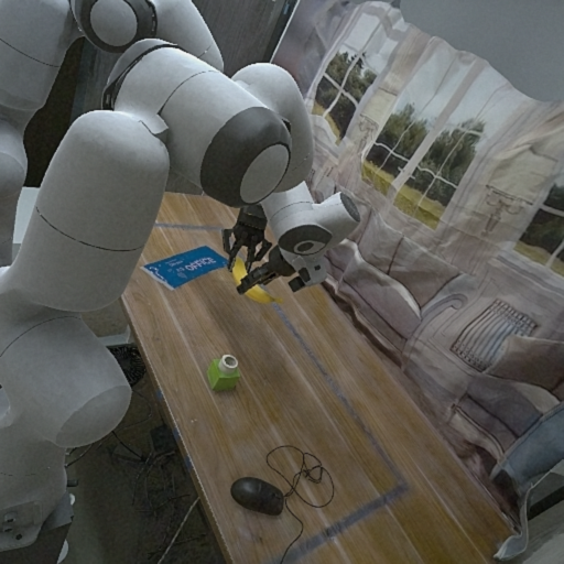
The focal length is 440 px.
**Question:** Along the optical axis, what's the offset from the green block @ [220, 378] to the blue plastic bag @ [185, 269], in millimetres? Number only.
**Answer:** 321

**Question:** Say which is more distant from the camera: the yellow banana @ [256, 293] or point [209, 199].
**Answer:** point [209, 199]

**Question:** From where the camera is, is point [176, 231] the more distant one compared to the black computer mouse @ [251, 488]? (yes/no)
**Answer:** yes

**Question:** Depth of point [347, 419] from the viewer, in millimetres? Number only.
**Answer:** 1149

